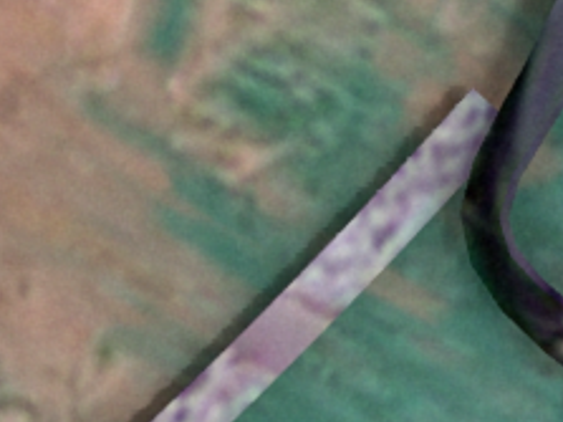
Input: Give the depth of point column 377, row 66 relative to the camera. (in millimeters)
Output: 219 mm
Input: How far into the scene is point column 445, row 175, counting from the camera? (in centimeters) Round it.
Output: 22 cm
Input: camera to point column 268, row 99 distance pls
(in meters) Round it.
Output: 0.22 m
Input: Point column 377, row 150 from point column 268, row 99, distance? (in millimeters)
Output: 18 mm
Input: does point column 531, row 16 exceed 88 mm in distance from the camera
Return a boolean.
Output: true
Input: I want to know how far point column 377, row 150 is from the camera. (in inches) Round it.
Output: 9 in
